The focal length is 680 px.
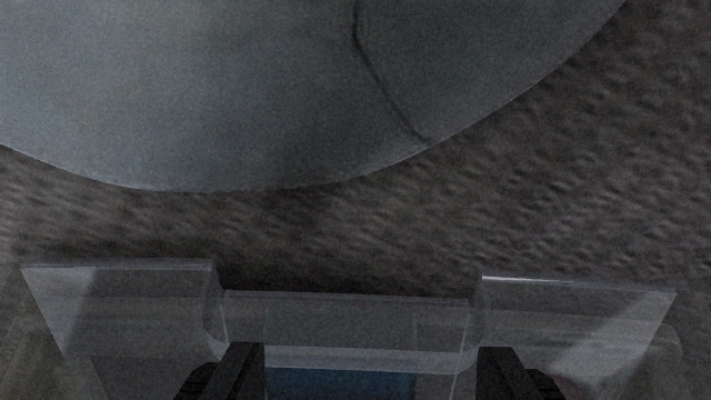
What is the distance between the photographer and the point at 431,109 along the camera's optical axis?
15.0 centimetres

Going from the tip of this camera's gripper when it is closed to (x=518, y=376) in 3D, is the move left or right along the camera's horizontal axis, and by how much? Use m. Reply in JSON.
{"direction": "right", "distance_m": 0.029}

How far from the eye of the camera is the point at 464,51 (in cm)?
14.3

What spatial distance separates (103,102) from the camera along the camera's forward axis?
158 mm

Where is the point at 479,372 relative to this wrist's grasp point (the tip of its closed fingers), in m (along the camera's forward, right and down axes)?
(0.000, 0.024, -0.004)

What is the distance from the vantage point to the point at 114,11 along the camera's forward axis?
148 millimetres

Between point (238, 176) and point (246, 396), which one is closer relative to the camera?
point (246, 396)

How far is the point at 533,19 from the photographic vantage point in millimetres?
136

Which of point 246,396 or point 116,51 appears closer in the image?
point 246,396

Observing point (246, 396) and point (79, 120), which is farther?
point (79, 120)

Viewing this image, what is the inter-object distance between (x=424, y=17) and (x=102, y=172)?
85 mm

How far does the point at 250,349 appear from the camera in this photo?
14.6 cm

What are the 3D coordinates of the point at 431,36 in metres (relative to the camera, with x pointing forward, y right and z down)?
(0.144, 0.016, -0.034)

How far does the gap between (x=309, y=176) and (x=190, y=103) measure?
32 millimetres

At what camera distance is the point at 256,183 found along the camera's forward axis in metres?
0.166

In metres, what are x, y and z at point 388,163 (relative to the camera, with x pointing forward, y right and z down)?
(0.160, 0.008, -0.008)

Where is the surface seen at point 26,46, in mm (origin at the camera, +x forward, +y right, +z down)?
(150, -72, -34)

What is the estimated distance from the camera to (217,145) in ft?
0.530

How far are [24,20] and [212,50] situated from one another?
0.132 ft

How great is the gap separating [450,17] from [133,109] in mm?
75

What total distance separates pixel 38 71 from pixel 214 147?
4.2cm

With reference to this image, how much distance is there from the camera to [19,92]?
15.4 centimetres

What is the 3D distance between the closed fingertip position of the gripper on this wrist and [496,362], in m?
0.029

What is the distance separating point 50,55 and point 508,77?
10.0 cm
